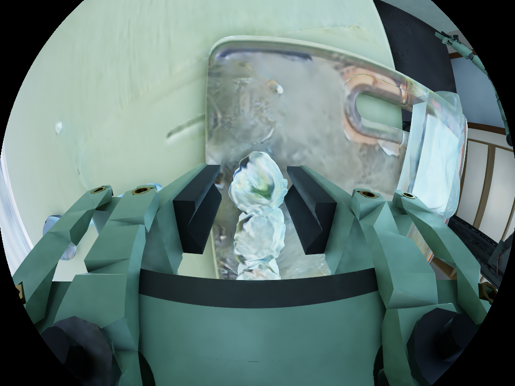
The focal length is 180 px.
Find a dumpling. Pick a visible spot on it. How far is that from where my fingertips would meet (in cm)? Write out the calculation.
Where the fingertips would meet: at (253, 182), depth ≈ 10.3 cm
Dumpling: at (254, 182), depth ≈ 9.4 cm
Forward = object depth − fingertip depth = 9.4 − 10.3 = -0.9 cm
Right of the fingertips ≈ 0.1 cm
Down from the fingertips ≈ 0.0 cm
Total distance = √(forward² + right² + down²) = √((-0.9)² + 0.1² + 0.0²) = 0.9 cm
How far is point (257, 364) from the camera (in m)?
0.012
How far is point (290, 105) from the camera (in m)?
0.103
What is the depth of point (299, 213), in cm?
7.8
